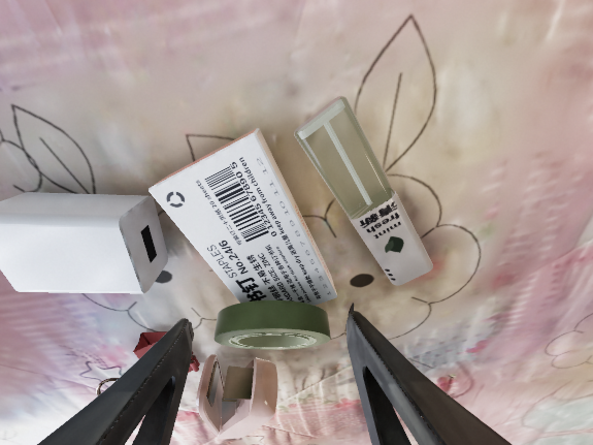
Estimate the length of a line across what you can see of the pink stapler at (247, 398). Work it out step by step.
Real size ≈ 4.0 cm
Opposite edges: (197, 394), (277, 401)
Size in pixels = √((277 − 197)² + (401 − 394)²) = 80 px
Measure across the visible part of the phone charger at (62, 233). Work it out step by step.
Real size ≈ 3.3 cm
Opposite edges: (62, 292), (63, 193)
Size in pixels = √((63 − 62)² + (292 − 193)²) = 99 px
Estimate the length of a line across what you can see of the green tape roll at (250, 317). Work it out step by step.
Real size ≈ 4.3 cm
Opposite edges: (215, 325), (328, 325)
Size in pixels = 328 − 215 = 113 px
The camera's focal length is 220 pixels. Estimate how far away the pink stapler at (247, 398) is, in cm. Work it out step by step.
Depth = focal length × real size ÷ size in pixels = 220 × 4.0 ÷ 80 = 11.0 cm
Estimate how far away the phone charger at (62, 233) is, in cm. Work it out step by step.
Depth = focal length × real size ÷ size in pixels = 220 × 3.3 ÷ 99 = 7.3 cm
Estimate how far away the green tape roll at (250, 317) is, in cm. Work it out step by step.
Depth = focal length × real size ÷ size in pixels = 220 × 4.3 ÷ 113 = 8.4 cm
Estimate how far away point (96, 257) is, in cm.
6.9
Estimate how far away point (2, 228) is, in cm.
6.3
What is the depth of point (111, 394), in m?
0.056
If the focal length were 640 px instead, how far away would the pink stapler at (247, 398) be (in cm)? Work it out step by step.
Depth = focal length × real size ÷ size in pixels = 640 × 4.0 ÷ 80 = 32.0 cm
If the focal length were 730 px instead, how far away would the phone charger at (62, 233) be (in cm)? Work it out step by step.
Depth = focal length × real size ÷ size in pixels = 730 × 3.3 ÷ 99 = 24.3 cm
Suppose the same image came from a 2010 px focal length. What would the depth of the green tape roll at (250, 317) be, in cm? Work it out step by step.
Depth = focal length × real size ÷ size in pixels = 2010 × 4.3 ÷ 113 = 76.5 cm
